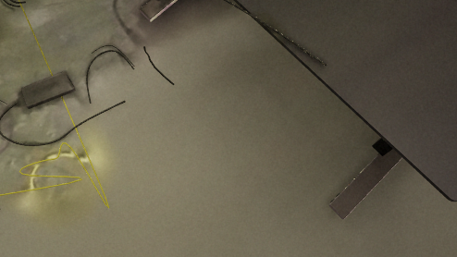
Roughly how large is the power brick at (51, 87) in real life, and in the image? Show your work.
Physical size ≈ 18.4 cm
Opposite edges: (24, 98), (71, 80)
Size in the image = √((71 − 24)² + (98 − 80)²) = 50 px
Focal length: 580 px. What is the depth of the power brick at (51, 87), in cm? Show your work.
Depth = focal length × physical size / size in the image = 580 × 18.4 / 50 = 213.4 cm
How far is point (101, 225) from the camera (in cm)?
198.5
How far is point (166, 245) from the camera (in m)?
1.957
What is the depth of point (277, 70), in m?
2.210
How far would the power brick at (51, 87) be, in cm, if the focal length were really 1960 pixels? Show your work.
Depth = focal length × physical size / size in the image = 1960 × 18.4 / 50 = 721.3 cm
